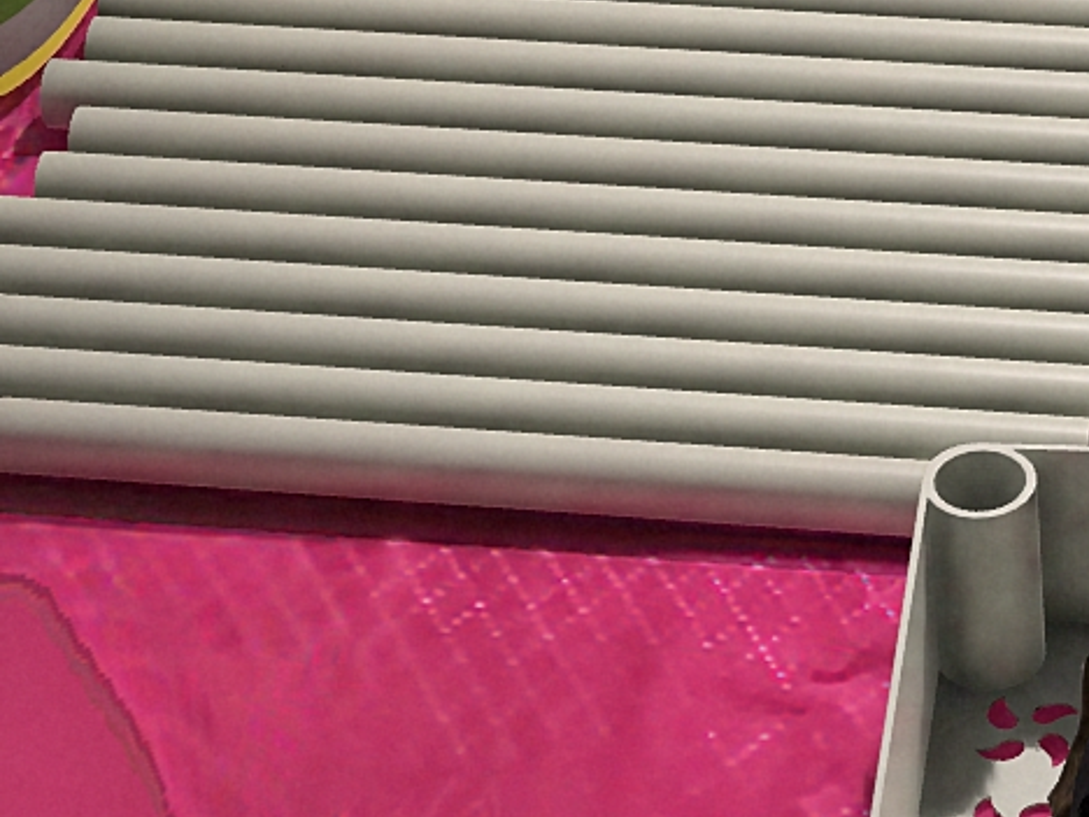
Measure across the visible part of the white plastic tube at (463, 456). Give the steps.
Actual size: about 1.7 cm
Edges: (460, 504), (465, 428)
Apparent size = sqrt((465 - 460)^2 + (504 - 428)^2) = 76 px
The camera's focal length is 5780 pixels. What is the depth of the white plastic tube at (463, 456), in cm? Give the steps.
Distance from the camera = focal length * actual size / apparent size = 5780 * 1.7 / 76 = 129.3 cm
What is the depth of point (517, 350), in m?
1.350
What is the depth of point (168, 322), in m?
1.365
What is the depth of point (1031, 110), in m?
1.416
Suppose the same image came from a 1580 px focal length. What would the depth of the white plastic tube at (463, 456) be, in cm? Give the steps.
Distance from the camera = focal length * actual size / apparent size = 1580 * 1.7 / 76 = 35.3 cm
